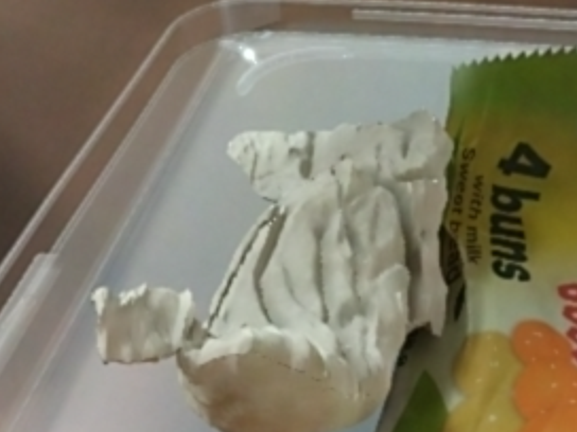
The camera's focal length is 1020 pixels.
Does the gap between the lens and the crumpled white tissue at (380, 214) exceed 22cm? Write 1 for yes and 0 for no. 0
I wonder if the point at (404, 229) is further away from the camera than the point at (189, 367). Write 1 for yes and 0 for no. 1
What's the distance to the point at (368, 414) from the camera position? 13.4cm.
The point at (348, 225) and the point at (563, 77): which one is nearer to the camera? The point at (348, 225).
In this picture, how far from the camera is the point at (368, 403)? 13.2cm.
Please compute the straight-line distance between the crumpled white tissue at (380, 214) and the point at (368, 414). 3.3cm.
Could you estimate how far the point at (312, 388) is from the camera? 12.3cm.
